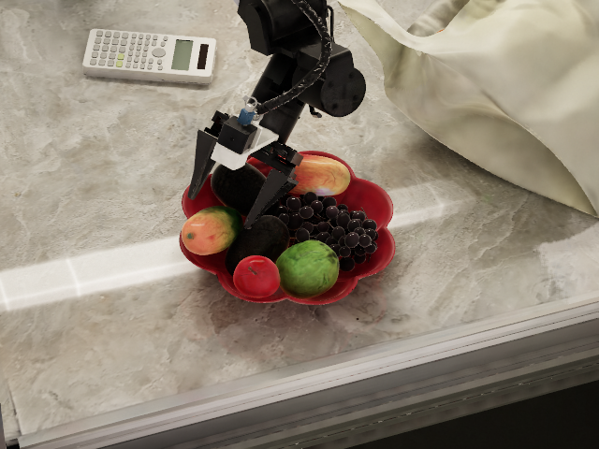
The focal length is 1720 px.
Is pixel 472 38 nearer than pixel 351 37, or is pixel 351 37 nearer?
pixel 472 38

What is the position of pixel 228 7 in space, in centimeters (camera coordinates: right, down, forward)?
(-9.5, -29.4, 231.8)

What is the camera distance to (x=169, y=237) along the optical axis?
2.013 meters

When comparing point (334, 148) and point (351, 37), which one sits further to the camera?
point (351, 37)

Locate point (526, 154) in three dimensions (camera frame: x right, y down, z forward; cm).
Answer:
(27.8, -8.6, 210.4)

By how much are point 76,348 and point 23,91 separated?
43.2cm

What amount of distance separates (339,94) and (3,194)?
1.503 ft

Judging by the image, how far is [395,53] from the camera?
2.099 metres

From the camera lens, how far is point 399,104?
6.926 feet

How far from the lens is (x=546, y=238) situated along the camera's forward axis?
2046 millimetres

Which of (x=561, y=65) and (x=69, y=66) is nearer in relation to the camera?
(x=561, y=65)

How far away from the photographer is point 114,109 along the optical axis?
2162 millimetres

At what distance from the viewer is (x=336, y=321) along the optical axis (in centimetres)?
193.7

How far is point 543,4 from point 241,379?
0.603m

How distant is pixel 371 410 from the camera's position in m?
1.942

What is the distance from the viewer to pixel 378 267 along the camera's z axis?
1.927 m

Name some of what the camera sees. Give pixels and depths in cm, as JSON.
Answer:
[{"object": "green round fruit", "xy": [302, 263], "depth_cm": 190.0}, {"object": "white calculator", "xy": [166, 51], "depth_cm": 222.1}]

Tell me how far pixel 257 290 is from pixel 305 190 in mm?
175
